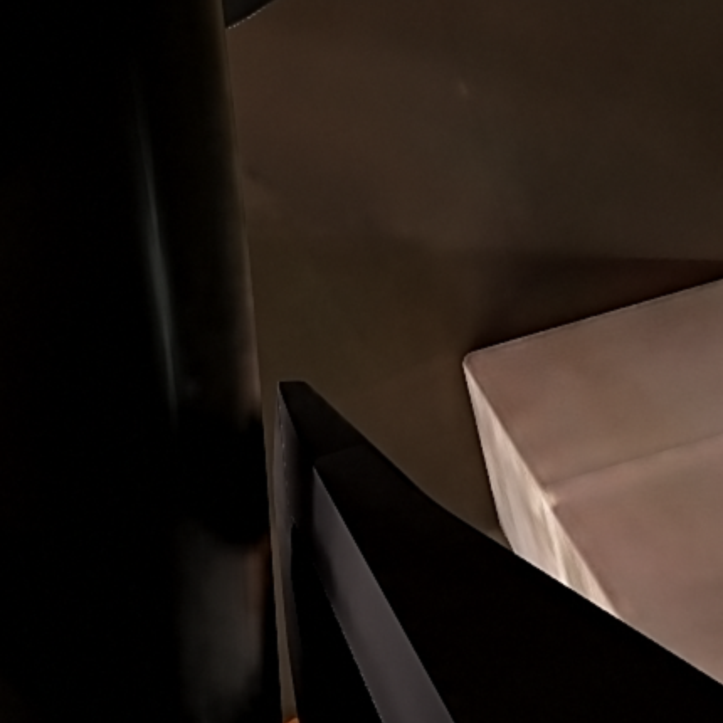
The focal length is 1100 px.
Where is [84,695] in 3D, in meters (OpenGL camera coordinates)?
(-0.021, -0.025, -0.084)

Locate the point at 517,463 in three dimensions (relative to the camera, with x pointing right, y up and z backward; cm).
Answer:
(13.7, -8.8, -107.7)

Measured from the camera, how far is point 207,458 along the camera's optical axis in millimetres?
84

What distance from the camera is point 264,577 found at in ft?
0.317

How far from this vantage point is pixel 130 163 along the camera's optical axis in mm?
73

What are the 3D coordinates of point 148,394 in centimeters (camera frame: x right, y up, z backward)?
(-1.5, -0.2, -7.9)

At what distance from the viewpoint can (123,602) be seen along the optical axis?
0.270 ft

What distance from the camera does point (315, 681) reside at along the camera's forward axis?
10.2 centimetres

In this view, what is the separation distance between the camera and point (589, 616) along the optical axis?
69 millimetres

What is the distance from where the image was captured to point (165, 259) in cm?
7.7

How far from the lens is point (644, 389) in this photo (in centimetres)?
108.4

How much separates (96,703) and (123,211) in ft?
0.123

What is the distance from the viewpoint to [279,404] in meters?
0.112
